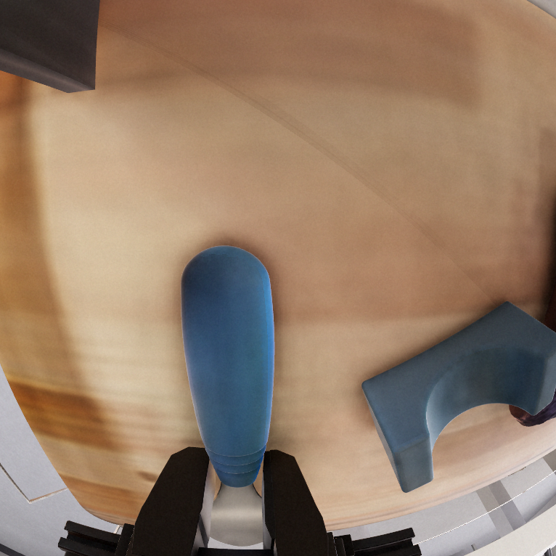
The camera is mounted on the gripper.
> Please determine whether pixel (81, 554) is closer to the camera than pixel (246, 494).
Yep.
> Depth estimate for the spoon near (223, 326), please. Answer in centimeters. Use a full sentence.
The distance between the lens and the spoon near (223, 326) is 6.5 cm.
> How far from the camera would you say pixel (241, 331) is in centimeters? Use a full sentence.
Pixel (241, 331) sits 6.6 cm from the camera.
> Would pixel (221, 276) be more than 4 cm from the camera in this shot?
Yep.
> Depth estimate for pixel (212, 382), please. Answer in centimeters. Use a full sentence.
In camera coordinates, pixel (212, 382) has a depth of 7.0 cm.
